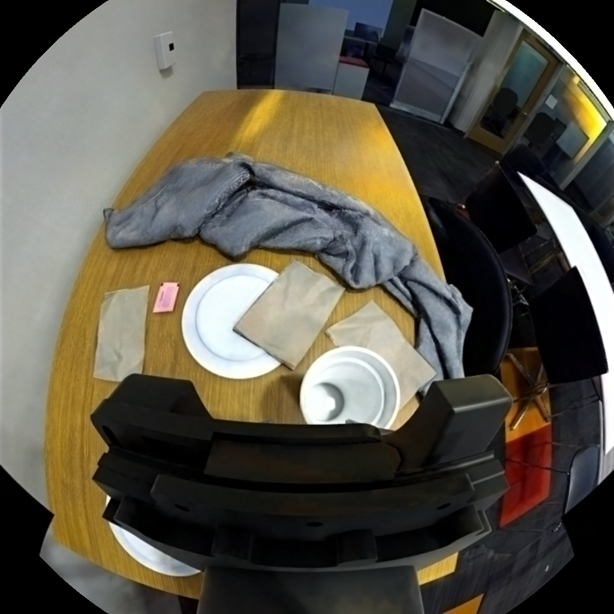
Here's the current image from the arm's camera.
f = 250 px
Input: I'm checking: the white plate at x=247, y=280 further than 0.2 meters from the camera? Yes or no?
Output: yes
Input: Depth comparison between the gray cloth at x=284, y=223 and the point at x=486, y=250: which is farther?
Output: point at x=486, y=250
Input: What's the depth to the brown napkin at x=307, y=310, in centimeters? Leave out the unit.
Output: 38.4
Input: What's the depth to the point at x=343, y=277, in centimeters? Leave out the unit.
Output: 40.2
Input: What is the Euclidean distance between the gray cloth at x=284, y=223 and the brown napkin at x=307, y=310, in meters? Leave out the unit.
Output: 0.146
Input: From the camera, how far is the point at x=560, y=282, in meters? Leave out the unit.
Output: 0.682
